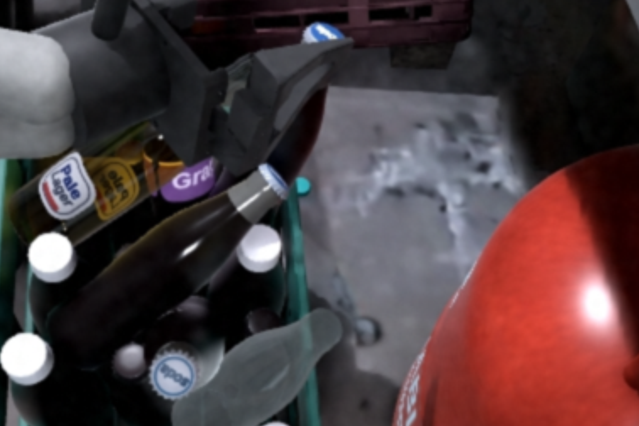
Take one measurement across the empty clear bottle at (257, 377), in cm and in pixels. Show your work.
Physical size ≈ 5.3 cm
Edge pixels: (236, 346), (280, 410)
Apparent size = √((280 − 236)² + (410 − 346)²) = 78 px
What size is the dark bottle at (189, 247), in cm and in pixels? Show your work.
Physical size ≈ 18.8 cm
Edge pixels: (59, 352), (268, 184)
Apparent size = √((268 − 59)² + (352 − 184)²) = 268 px
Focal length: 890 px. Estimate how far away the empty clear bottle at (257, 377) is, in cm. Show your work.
Depth = focal length × physical size / apparent size = 890 × 5.3 / 78 = 60.5 cm
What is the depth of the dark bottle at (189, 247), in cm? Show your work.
Depth = focal length × physical size / apparent size = 890 × 18.8 / 268 = 62.4 cm
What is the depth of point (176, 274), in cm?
61.3
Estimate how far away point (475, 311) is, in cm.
54.5
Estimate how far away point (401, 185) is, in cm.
100.5
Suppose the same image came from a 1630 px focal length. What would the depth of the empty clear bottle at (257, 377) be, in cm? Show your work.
Depth = focal length × physical size / apparent size = 1630 × 5.3 / 78 = 110.8 cm
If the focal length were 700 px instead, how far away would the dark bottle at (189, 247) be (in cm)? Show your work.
Depth = focal length × physical size / apparent size = 700 × 18.8 / 268 = 49.1 cm
